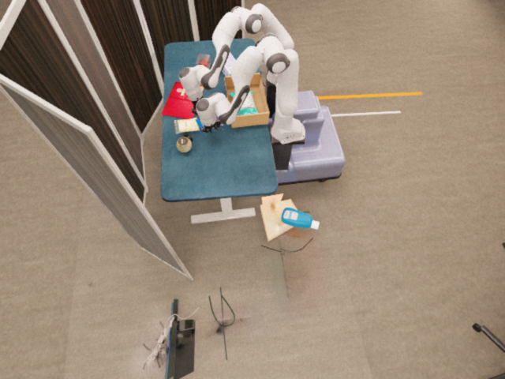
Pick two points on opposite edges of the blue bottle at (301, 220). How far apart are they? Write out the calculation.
Actual span ≈ 29.7 cm
Opposite edges: (281, 213), (318, 226)
Apparent span = √((318 - 281)² + (226 - 213)²) = 39 px
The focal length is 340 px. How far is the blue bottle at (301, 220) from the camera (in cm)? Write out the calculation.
Depth = focal length × actual span / apparent span = 340 × 29.7 / 39 = 258.9 cm
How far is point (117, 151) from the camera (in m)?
2.196
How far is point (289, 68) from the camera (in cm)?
167.4
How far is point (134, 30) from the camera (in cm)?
251.6
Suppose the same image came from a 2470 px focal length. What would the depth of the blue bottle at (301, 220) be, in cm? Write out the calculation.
Depth = focal length × actual span / apparent span = 2470 × 29.7 / 39 = 1881.0 cm
